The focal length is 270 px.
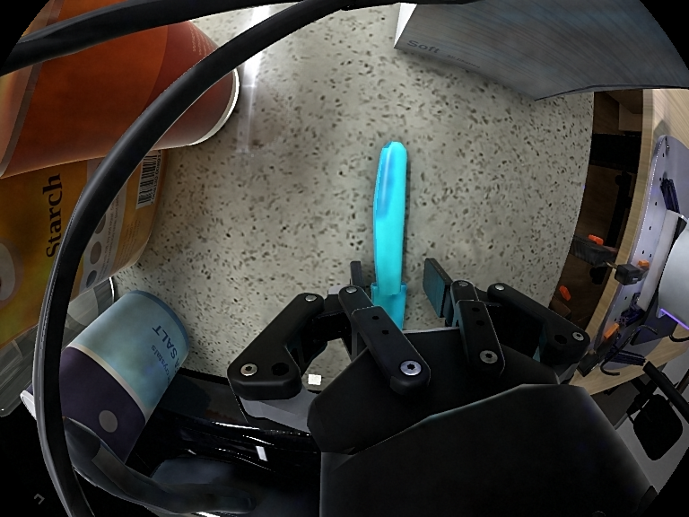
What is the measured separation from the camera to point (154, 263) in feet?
0.59

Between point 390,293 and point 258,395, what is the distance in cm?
11.8

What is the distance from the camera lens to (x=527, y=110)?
0.14 meters

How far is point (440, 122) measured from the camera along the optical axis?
0.15 m

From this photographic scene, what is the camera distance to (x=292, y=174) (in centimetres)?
15.8

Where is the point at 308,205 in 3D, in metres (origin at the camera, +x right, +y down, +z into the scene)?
(-0.023, -0.033, 0.166)

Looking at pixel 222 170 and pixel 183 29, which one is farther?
pixel 222 170

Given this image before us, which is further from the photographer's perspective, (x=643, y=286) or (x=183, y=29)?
(x=643, y=286)

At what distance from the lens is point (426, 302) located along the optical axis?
0.19 metres

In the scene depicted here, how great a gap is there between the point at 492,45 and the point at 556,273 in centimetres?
19.0

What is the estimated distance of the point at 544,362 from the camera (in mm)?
78

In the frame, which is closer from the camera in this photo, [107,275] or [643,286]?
[107,275]

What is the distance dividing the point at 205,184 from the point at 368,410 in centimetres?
16.3

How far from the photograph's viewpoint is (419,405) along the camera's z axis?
0.06m

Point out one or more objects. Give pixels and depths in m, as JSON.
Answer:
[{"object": "cyan knife", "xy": [393, 202], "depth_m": 0.151}]

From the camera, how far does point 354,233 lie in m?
0.17

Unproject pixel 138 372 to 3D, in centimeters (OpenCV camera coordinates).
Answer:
(-14.1, 7.8, 13.6)

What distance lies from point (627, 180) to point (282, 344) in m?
1.79
